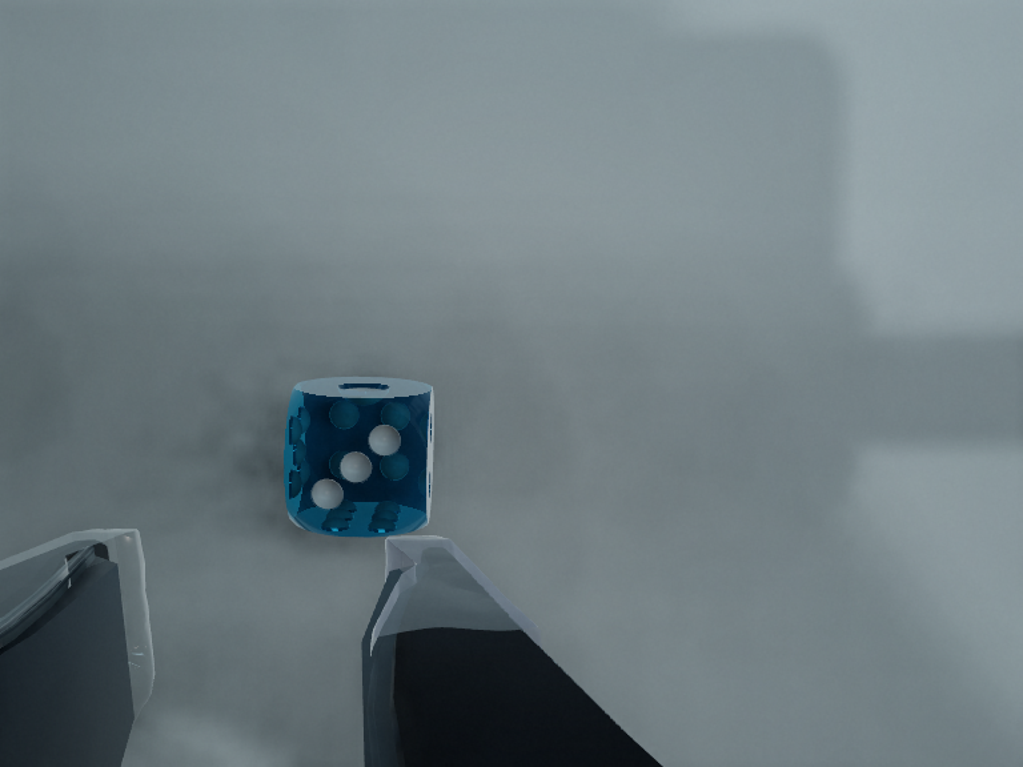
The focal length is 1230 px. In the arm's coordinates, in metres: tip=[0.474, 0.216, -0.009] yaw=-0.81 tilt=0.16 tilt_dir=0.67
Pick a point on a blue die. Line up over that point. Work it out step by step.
Blue die: at (331, 472)
Where the gripper would land: (321, 531)
Offset right in the image ≈ 0.001 m
Offset up in the image ≈ 0.005 m
Image right, in the arm's axes = (cos(yaw), sin(yaw)) = (cos(-0.81), sin(-0.81)) = (0.689, -0.724)
Image up, in the arm's axes = (-sin(yaw), cos(yaw)) = (0.724, 0.689)
Move = offset right × image right + offset up × image up = 0.001 × (0.689, -0.724) + 0.005 × (0.724, 0.689) = (0.004, 0.003) m
New position = tip + move = (0.474, 0.216) + (0.004, 0.003) = (0.478, 0.219) m
Length of the move = √(0.004² + 0.003²) = 0.005 m
Lined up already (within 0.02 m)? 0.005 < 0.02, so yes
